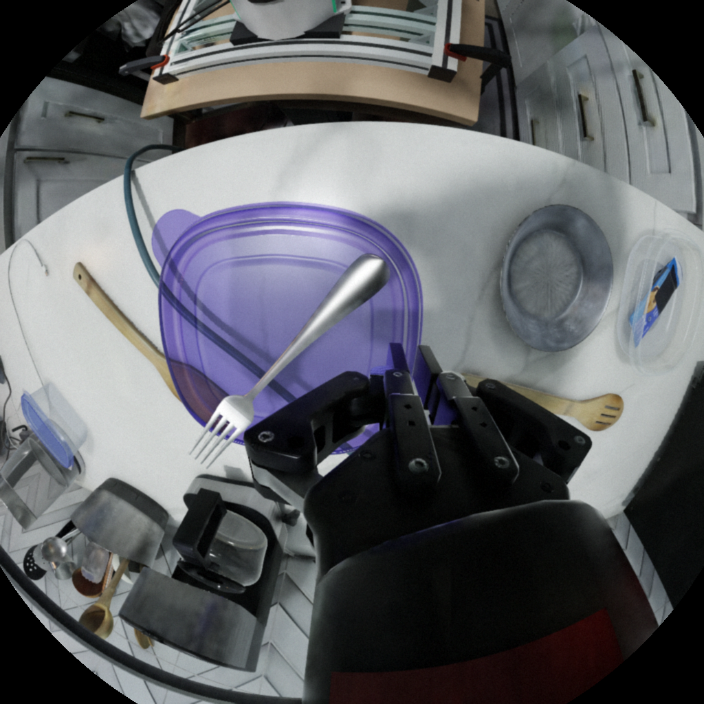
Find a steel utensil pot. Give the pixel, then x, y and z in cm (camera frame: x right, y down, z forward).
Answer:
[111,520], at (-44.1, 30.9, 32.2)

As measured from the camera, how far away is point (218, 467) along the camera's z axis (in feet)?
1.133

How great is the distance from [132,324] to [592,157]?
994mm

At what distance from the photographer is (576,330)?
0.216 m

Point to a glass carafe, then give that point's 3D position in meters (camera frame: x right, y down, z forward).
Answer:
[207, 535], at (-0.172, 0.217, 0.258)

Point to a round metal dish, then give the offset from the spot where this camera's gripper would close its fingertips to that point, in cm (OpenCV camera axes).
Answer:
(547, 298), offset (15.5, -5.6, 5.7)

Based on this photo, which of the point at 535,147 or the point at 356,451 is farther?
the point at 535,147

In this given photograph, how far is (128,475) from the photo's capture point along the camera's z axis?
397 millimetres

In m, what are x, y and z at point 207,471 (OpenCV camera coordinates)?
(-0.210, 0.174, 0.353)

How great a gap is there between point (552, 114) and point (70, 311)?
48.67 inches

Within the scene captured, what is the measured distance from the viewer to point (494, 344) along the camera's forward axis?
25.0 centimetres

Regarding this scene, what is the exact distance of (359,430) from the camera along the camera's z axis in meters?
0.121

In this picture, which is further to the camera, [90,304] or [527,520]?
[90,304]

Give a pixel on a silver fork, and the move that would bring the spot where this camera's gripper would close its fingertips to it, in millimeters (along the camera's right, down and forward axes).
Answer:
(364,275), offset (-26, -45, -21)

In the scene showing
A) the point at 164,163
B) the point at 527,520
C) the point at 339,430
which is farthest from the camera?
the point at 164,163

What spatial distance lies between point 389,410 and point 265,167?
22.0 centimetres

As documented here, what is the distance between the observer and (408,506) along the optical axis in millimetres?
63

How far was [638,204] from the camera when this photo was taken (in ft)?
0.551

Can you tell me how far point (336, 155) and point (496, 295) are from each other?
0.183 meters

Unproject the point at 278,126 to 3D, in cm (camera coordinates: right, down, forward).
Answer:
(-29.7, -91.7, 87.2)

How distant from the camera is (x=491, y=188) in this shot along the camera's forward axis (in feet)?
0.630
